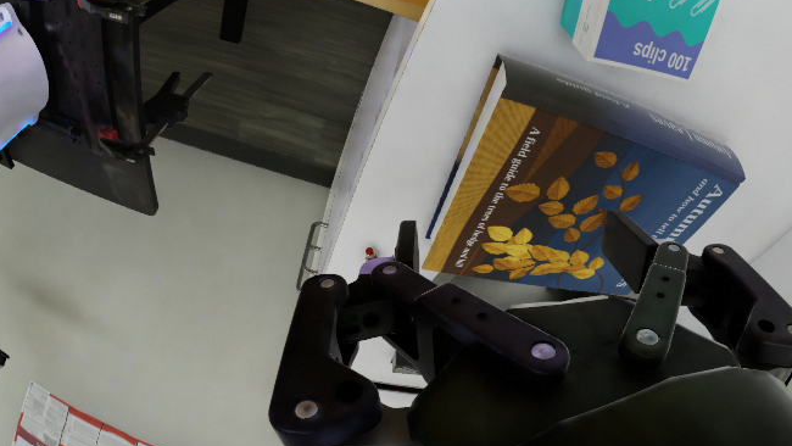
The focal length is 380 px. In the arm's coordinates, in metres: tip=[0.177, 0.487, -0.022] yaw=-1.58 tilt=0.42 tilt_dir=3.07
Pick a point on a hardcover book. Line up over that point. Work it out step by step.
Hardcover book: at (503, 187)
Going straight down, the gripper lands at: (491, 128)
Gap right in the picture ≈ 0.011 m
Gap up in the picture ≈ -0.050 m
Picture right, in the arm's axes = (cos(yaw), sin(yaw)) = (cos(-1.58), sin(-1.58)) = (-0.009, -1.000)
Picture up, in the arm's axes = (-sin(yaw), cos(yaw)) = (1.000, -0.009)
Move = gap right × picture right + gap up × picture up = 0.011 × (-0.009, -1.000) + (-0.050) × (1.000, -0.009) = (-0.050, -0.011) m
New position = tip + move = (0.177, 0.487) + (-0.050, -0.011) = (0.127, 0.476) m
Length of the move = √((-0.050)² + (-0.011)²) = 0.051 m
Already lined up (within 0.02 m)? 0.051 ≥ 0.02, so no
